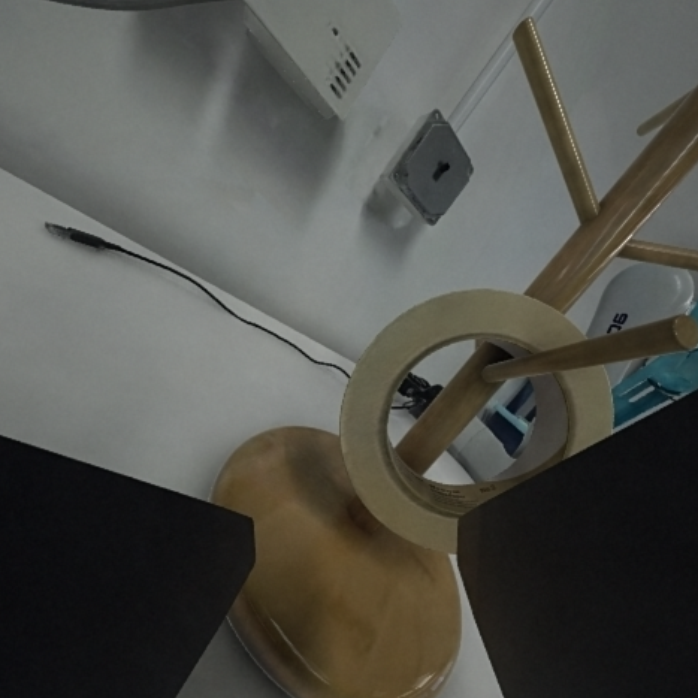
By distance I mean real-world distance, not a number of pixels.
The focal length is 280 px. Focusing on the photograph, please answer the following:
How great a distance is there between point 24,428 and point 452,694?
0.713 feet

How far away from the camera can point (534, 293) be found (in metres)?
0.128

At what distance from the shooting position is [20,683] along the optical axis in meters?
0.026

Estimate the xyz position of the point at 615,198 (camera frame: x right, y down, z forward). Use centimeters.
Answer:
(12.6, -6.7, 11.9)

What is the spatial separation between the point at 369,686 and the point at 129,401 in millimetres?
171

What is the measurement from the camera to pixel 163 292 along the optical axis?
31.8 cm

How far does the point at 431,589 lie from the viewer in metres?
0.138

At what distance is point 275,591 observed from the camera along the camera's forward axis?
10.1 cm

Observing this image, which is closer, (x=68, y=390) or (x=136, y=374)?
(x=68, y=390)

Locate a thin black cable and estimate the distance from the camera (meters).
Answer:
(94,242), 0.307 meters

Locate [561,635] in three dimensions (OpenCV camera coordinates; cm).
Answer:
(2.2, 3.0, 2.3)

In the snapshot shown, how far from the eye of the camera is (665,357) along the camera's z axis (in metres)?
0.130

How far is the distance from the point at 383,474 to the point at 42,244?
31.5 centimetres

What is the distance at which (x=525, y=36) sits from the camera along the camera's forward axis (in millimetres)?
125

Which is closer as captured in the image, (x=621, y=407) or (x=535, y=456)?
(x=535, y=456)

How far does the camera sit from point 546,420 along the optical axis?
11.6 cm

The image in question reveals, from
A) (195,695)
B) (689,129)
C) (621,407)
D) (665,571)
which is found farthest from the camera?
(621,407)

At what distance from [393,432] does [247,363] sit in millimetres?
200
